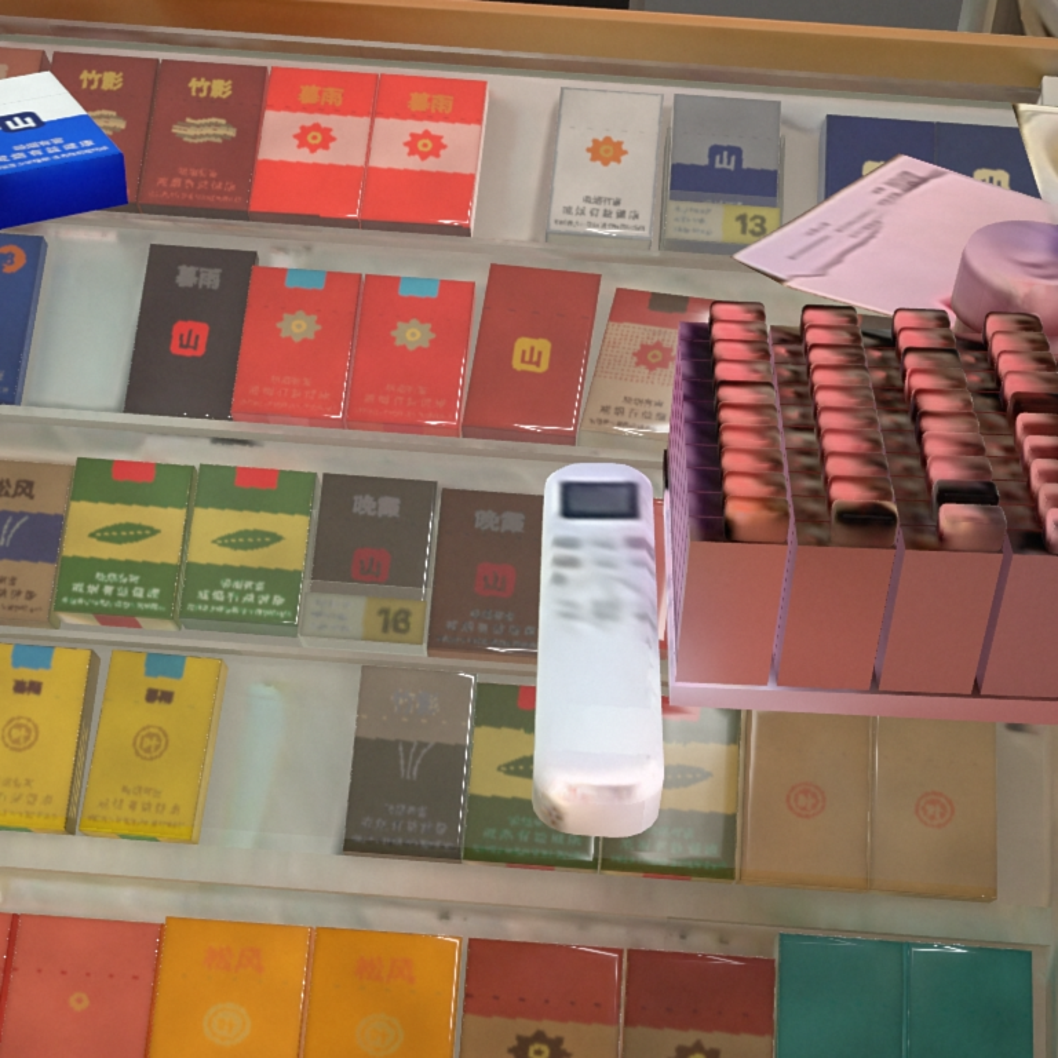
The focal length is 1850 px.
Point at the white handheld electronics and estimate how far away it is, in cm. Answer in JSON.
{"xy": [579, 641], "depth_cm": 49.7}
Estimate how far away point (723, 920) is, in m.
0.82
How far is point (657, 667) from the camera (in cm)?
49.3
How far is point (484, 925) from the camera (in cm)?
83.1
